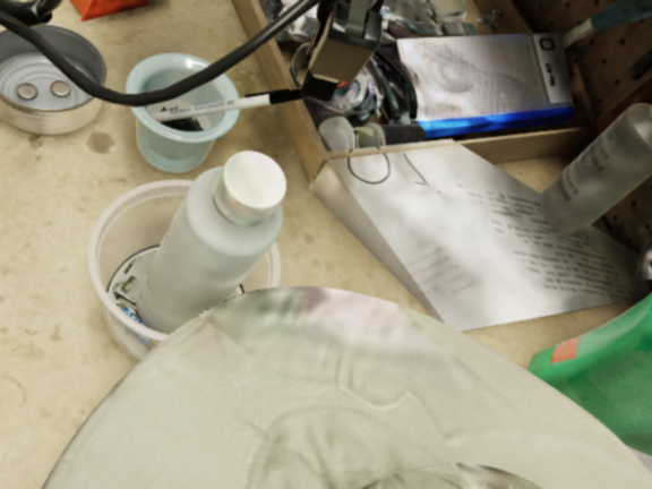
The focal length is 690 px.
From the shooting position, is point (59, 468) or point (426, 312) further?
point (426, 312)

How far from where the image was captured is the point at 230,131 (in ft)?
1.874

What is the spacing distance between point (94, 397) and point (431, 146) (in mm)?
333

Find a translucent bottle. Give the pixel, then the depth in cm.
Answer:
[627, 146], 52.5 cm

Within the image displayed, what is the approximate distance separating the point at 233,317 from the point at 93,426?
0.096 meters

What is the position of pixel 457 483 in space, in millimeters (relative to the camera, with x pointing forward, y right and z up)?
(342, 65, -119)

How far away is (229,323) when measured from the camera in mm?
397

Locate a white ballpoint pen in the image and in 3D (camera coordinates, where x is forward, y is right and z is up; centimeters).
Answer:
(265, 97), at (48.9, -4.3, 10.5)

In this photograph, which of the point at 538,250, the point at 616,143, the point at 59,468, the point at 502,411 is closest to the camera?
the point at 59,468

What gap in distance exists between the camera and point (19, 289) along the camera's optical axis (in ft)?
1.457

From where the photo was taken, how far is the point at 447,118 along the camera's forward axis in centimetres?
61.8

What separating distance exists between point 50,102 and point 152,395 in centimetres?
27.4

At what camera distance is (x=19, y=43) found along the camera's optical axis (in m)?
0.525

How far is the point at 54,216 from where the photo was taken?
0.479 metres

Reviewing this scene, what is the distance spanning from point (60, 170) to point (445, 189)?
0.304 metres

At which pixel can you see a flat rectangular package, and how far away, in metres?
(495, 67), 0.649 metres

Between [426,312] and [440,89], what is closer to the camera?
[426,312]

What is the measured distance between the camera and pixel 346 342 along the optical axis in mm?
410

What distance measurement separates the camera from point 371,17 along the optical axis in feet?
1.190

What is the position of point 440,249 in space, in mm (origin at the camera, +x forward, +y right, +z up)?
(556, 93, -4)

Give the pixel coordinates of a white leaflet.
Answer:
(397, 206)
